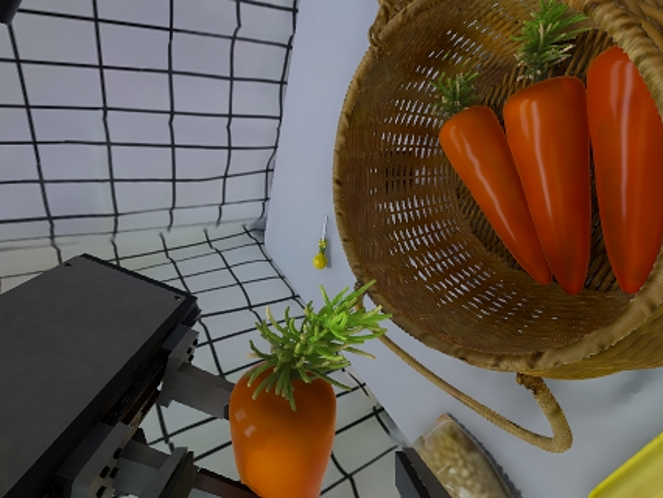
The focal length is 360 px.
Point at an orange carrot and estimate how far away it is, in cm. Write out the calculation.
Location: (268, 436)
Edges: (256, 492), (331, 300)
Span in the image = sqrt((331 - 256)^2 + (492 - 300)^2) = 206 px
Actual span: about 8.6 cm
Distance = focal length * actual span / span in the image = 360 * 8.6 / 206 = 15.0 cm
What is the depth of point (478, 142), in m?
0.275
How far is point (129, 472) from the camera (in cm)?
14.8
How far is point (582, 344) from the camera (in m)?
0.154
